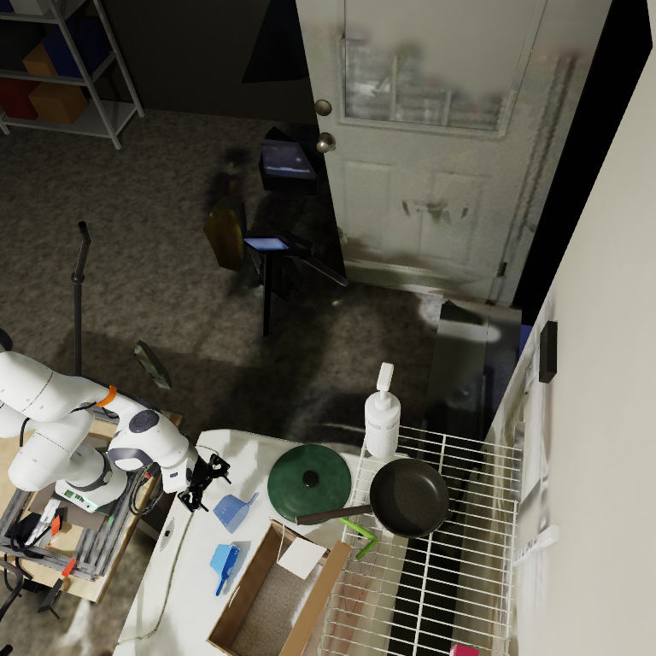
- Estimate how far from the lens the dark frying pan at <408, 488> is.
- 1.27 meters
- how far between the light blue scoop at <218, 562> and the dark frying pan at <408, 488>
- 0.57 meters
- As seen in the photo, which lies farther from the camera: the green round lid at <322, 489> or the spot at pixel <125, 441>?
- the green round lid at <322, 489>
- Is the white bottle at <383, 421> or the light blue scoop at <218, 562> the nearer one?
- the white bottle
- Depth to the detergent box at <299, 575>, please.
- 1.22 meters
